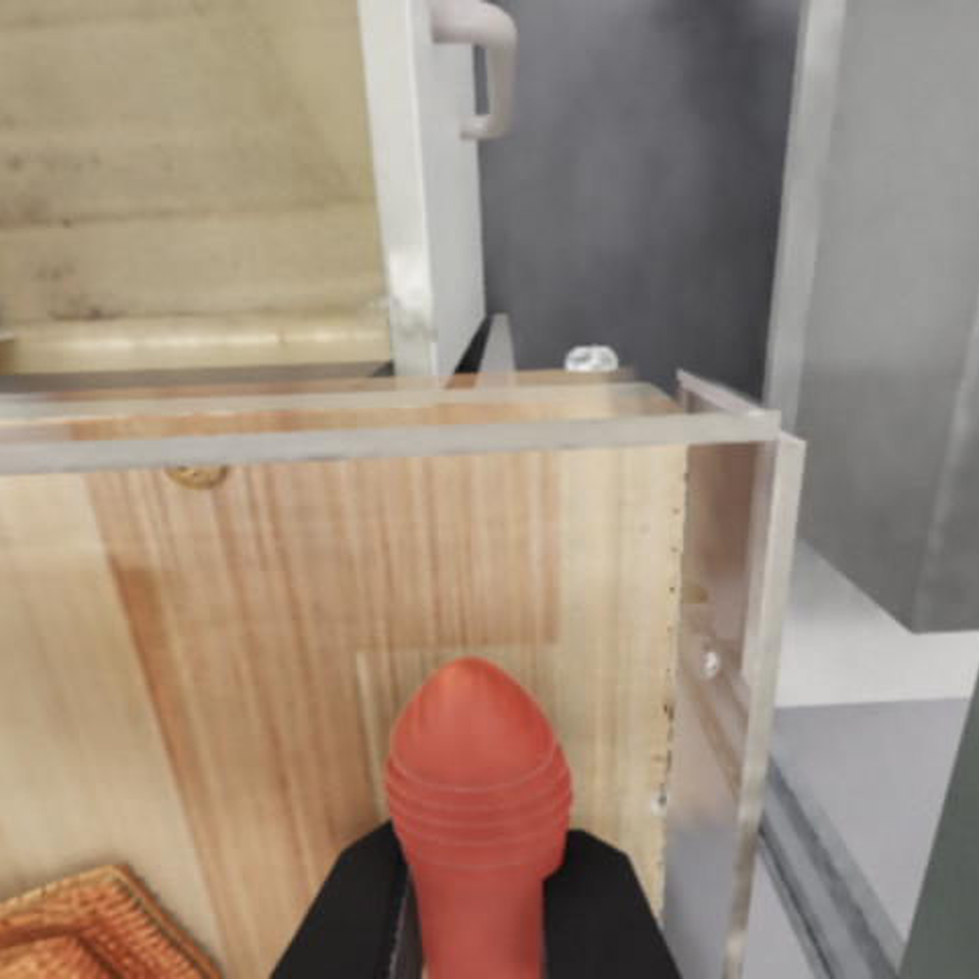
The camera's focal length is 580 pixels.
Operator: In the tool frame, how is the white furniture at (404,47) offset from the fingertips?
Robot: 0.8 inches left, then 5.2 inches up, then 3.2 inches forward
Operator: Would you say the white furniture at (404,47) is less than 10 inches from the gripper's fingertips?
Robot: Yes
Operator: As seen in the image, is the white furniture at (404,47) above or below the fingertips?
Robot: Above
